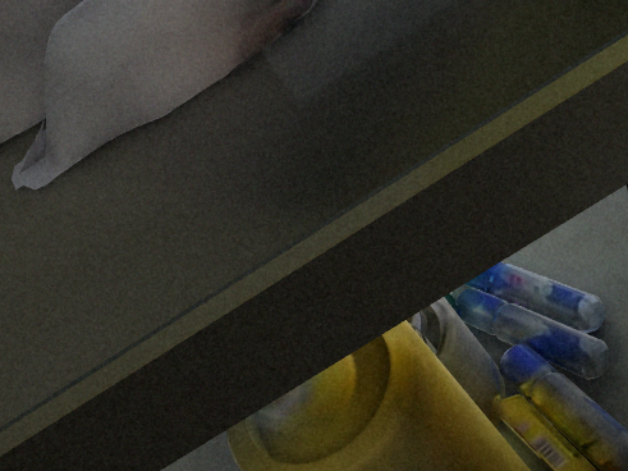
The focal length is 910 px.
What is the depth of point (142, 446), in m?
0.328
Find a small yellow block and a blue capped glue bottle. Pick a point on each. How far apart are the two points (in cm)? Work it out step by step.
Small yellow block: at (553, 447), depth ≈ 66.2 cm
Blue capped glue bottle: at (569, 411), depth ≈ 65.9 cm
Offset in the image plane ≈ 2.9 cm
Depth offset = 66.2 - 65.9 = 0.3 cm
Distance = sqrt(offset in the image plane^2 + depth offset^2) = sqrt(2.9^2 + 0.3^2) = 2.9 cm
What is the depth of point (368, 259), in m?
0.302
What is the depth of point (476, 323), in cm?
75.4
